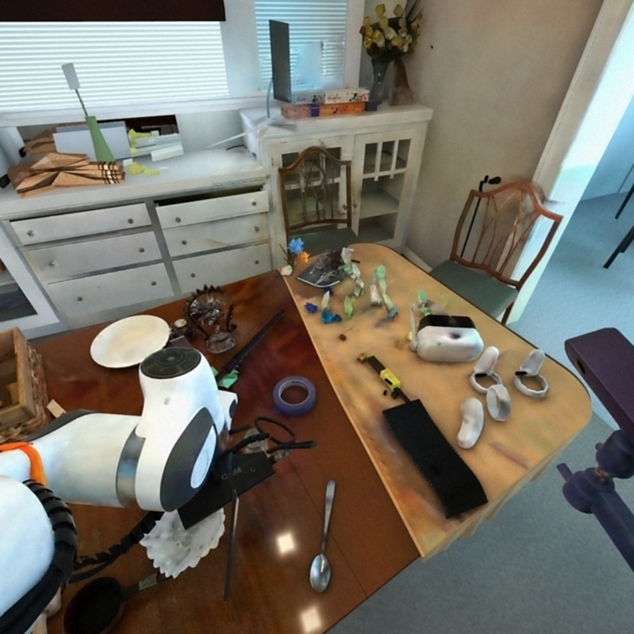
**Question:** Tell me the distance from the camera to the ornamental sculpture near (222, 337). (Unit: inches)
**Answer:** It's 41.3 inches away.

**Question:** In this image, which is closer: pixel (570, 420) or the black measuring cup near (92, 615)?
**Answer:** The closer one is the black measuring cup near (92, 615).

**Question:** Depth to the chair near (315, 244), please. (Unit: inches)
**Answer:** 84.7 inches, roughly.

**Question:** How far is pixel (60, 233) beyond pixel (131, 594) as seen from the camera? (Unit: inches)
**Answer:** It's 49.3 inches deeper.

**Question:** which of pixel (353, 312) and the headset near (447, 342) does the camera see from farther away
**Answer:** That would be pixel (353, 312).

